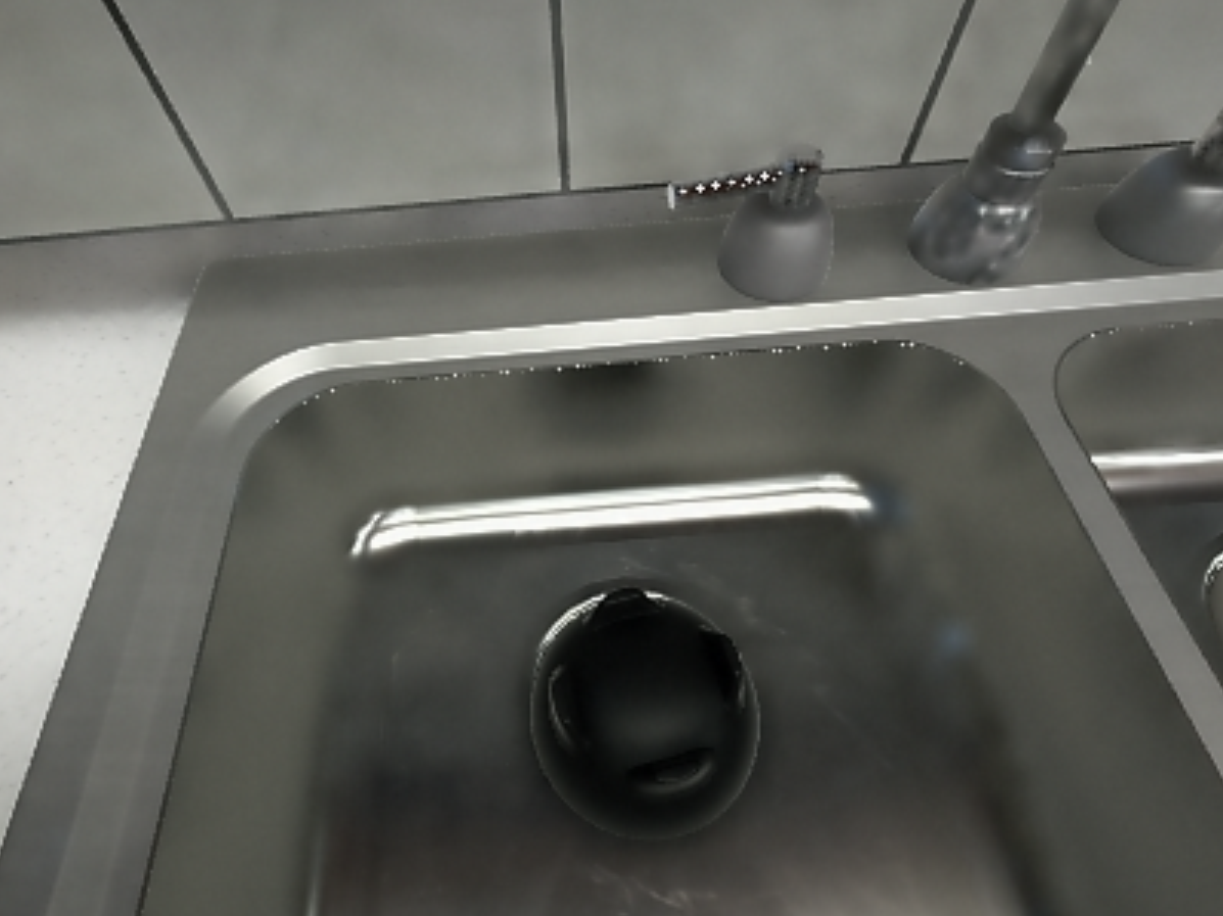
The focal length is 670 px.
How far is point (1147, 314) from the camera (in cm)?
33.7
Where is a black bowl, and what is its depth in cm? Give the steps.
Location: (614, 684)
Opposite edges: (539, 665), (750, 771)
Apparent size = √((750 − 539)² + (771 − 665)²) = 236 px
True size ≈ 11.3 cm
Distance from the camera = focal length × true size / apparent size = 670 × 11.3 / 236 = 32.1 cm
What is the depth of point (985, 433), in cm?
33.1
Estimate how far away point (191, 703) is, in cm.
25.7
